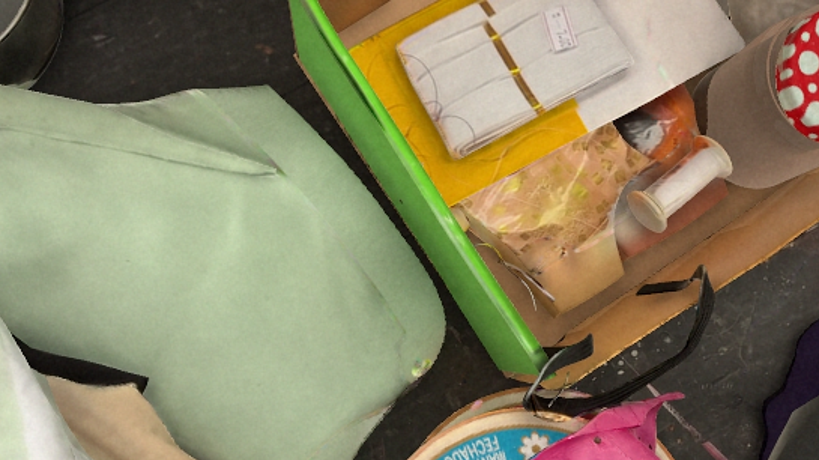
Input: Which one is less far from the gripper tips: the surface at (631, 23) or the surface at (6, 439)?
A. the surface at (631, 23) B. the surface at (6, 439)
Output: B
